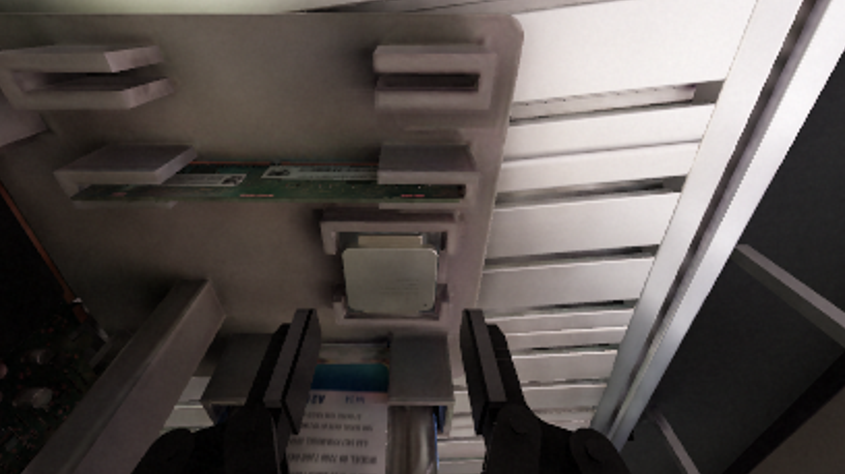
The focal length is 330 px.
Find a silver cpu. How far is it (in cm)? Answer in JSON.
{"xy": [382, 278], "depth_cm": 15.1}
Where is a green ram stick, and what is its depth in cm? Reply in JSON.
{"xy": [204, 176], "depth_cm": 12.3}
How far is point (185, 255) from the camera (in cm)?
16.4
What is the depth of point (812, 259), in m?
1.243
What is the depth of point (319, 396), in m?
0.171
